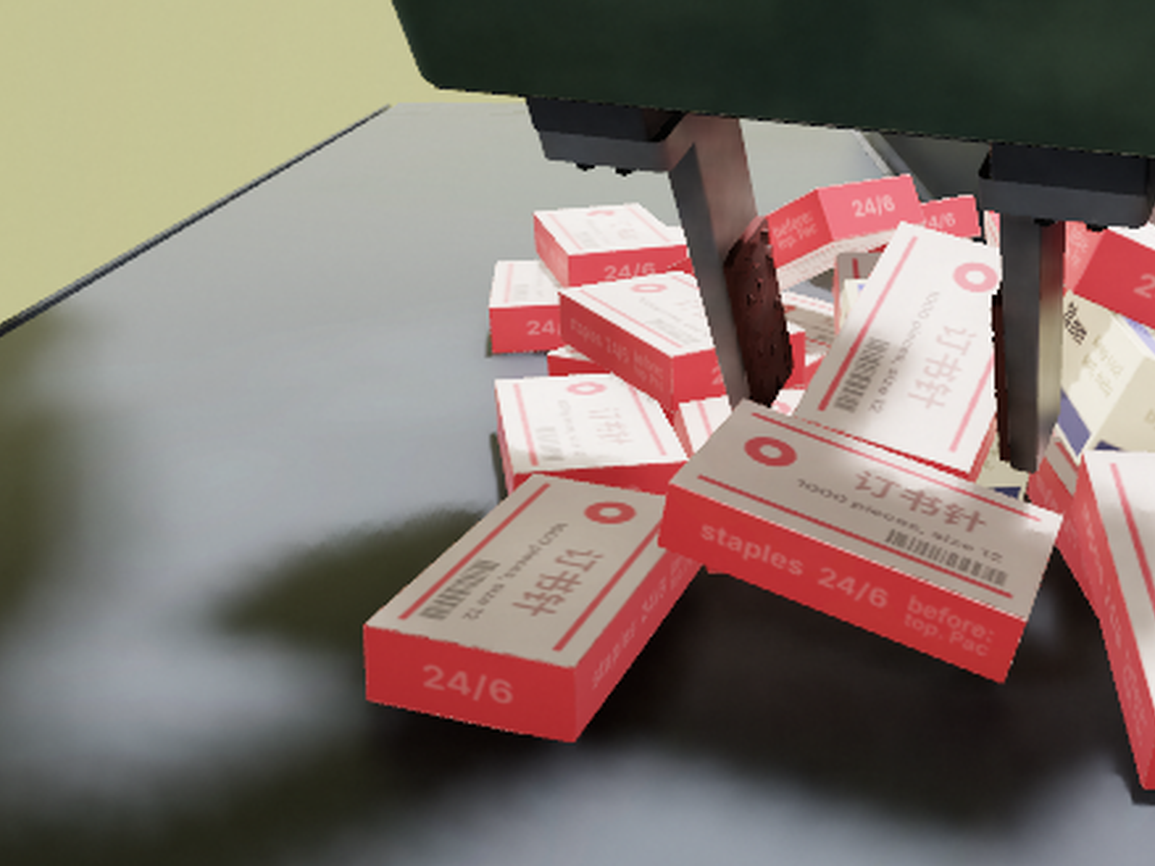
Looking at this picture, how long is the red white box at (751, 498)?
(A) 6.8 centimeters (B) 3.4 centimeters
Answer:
(A)
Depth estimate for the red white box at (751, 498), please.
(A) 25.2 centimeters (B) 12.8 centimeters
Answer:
(A)
